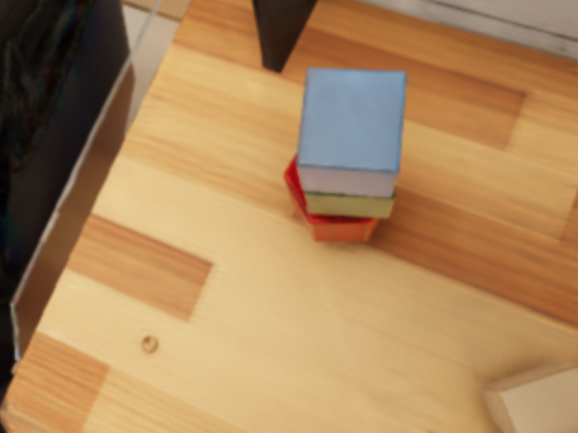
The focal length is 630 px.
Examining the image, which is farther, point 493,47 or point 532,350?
point 493,47

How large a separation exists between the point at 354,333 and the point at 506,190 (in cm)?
8.7

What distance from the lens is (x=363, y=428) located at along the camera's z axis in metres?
0.257

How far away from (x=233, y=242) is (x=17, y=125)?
0.763 feet

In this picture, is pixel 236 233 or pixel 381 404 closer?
pixel 381 404

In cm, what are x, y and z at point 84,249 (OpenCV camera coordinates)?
(-9.4, 1.5, 28.3)

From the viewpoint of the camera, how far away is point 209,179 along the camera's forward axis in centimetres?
28.5

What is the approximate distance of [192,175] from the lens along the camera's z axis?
0.286m

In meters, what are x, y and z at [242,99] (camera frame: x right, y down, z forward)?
(-0.022, -0.054, 0.292)

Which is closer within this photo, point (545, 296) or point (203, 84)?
point (545, 296)

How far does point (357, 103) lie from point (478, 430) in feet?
0.481

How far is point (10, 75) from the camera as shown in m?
0.404

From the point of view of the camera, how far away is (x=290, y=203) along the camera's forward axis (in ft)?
0.918

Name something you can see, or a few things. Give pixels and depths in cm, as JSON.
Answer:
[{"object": "wooden block", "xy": [528, 417], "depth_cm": 22.5}, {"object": "red block", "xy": [316, 223], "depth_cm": 23.7}, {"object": "blue box", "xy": [363, 132], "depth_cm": 18.0}]

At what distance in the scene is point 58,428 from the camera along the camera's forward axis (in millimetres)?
266

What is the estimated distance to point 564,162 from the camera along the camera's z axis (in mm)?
274

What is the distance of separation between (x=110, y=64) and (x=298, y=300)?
37.7cm

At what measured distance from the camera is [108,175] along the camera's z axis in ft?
0.950
